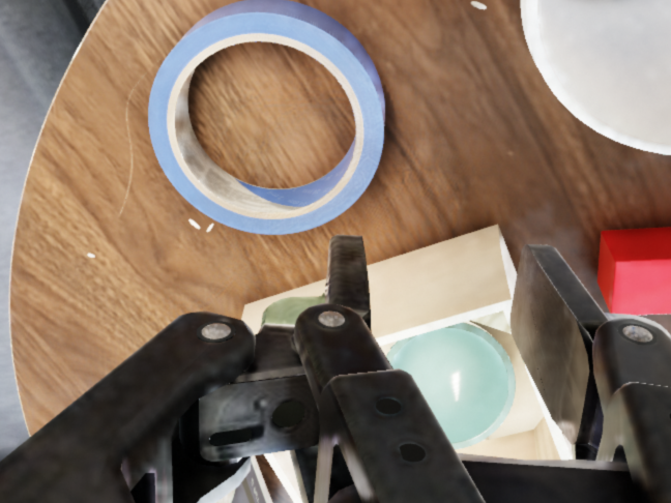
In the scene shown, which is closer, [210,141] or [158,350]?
[158,350]

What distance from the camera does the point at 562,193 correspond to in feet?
1.13

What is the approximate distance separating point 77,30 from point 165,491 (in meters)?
1.32

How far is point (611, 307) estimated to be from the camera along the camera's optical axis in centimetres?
34.2

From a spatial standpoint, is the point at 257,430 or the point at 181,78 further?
the point at 181,78

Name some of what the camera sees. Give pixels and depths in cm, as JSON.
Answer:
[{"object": "blue tape", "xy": [363, 155], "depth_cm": 31.6}]

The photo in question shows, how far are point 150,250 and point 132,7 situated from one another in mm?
120

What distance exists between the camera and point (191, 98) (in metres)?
0.33

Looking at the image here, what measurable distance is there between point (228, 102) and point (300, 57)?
3.9 centimetres

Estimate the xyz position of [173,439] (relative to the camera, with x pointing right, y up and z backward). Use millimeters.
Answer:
(-27, -31, -127)

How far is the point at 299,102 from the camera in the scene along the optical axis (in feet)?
1.09

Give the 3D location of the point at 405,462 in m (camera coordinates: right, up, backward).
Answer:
(0.008, -0.024, -0.087)

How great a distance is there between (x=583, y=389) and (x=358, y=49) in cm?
20.8

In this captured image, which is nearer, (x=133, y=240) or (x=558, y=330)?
(x=558, y=330)

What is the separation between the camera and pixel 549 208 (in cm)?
35.0

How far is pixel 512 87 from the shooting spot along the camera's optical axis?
322 millimetres

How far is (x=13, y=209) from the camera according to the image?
1.13 m

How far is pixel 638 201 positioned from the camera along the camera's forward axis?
0.34 metres
